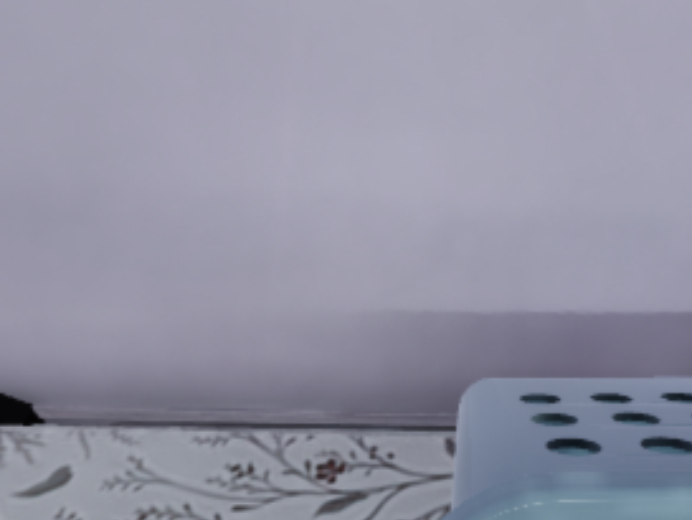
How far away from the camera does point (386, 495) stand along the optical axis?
32.6 cm

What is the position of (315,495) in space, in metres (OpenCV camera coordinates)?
(-0.012, 0.131, 0.331)

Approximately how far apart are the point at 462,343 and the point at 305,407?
0.379 feet

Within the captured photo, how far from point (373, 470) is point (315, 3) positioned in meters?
0.245

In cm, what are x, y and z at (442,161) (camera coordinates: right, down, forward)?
(5.0, -4.7, 28.2)

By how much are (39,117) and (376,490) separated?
249 millimetres

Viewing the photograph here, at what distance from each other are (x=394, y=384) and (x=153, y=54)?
0.223m

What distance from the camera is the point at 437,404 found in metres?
0.379

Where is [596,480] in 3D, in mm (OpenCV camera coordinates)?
(28, 24, 60)

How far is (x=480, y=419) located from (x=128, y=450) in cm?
31.2

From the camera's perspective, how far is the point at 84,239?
337 millimetres

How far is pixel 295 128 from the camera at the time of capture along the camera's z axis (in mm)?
283

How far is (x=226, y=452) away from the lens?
0.362m

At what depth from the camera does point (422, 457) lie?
344 millimetres

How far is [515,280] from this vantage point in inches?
12.41

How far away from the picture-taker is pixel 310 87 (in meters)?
0.271

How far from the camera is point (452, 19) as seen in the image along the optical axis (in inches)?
9.65
